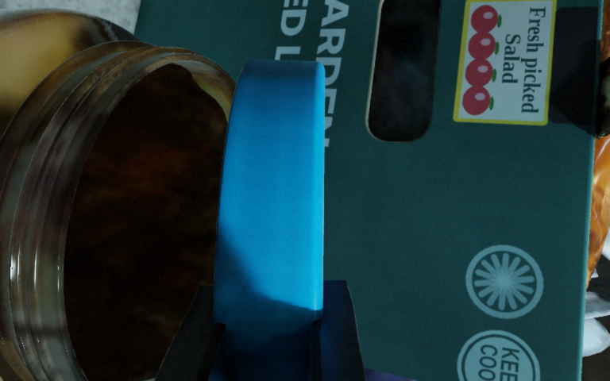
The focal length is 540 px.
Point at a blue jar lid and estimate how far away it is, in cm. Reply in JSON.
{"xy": [251, 296], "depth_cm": 7.9}
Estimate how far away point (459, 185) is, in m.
0.29
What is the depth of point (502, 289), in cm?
27.1
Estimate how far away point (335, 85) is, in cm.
32.3
